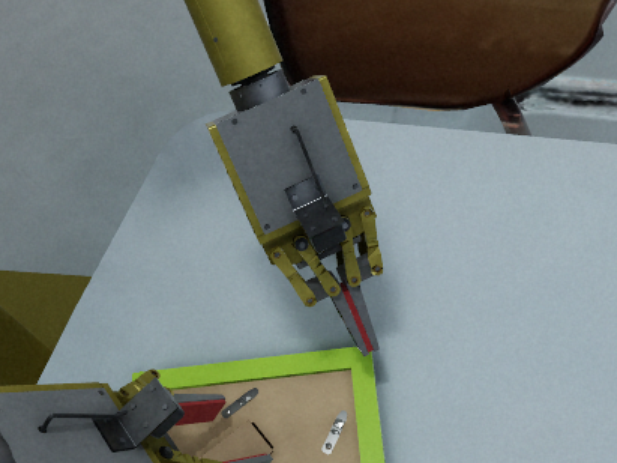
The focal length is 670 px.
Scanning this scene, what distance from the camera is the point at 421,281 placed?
0.63 meters

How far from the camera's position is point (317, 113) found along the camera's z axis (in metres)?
0.47

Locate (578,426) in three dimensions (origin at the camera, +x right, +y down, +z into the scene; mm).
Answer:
(212, 153, 534)

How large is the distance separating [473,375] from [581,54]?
457 millimetres

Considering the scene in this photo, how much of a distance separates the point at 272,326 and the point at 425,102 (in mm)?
409

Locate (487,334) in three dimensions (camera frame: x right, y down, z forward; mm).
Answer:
(155, 90, 588)

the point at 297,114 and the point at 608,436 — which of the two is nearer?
the point at 297,114

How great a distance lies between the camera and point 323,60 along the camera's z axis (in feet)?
2.96

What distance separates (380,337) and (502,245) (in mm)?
146

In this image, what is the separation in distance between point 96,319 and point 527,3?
1.993ft

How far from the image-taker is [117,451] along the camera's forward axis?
396 millimetres

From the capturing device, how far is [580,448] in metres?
0.52

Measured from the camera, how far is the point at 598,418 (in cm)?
53.4

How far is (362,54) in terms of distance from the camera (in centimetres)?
89.6

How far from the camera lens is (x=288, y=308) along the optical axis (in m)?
0.63

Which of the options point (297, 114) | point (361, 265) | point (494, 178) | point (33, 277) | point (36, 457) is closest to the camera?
point (36, 457)

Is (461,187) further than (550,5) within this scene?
No
